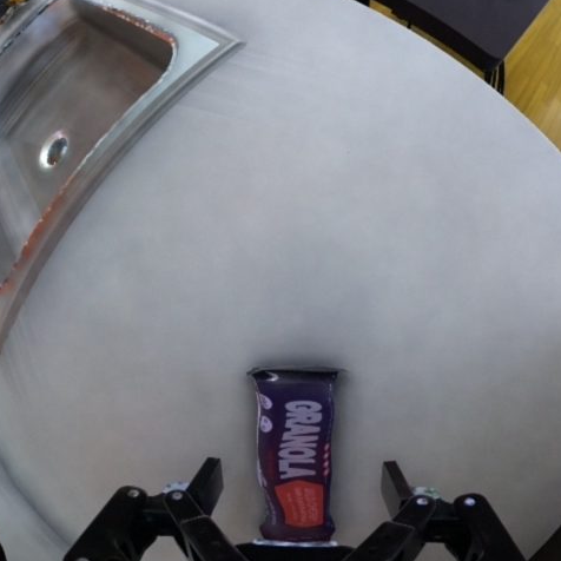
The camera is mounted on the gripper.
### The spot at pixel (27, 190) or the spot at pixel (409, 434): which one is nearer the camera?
The spot at pixel (409, 434)

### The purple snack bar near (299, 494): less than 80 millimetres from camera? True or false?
False

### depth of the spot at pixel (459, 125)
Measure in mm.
Approximately 178 millimetres

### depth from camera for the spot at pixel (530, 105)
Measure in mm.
Approximately 999 millimetres

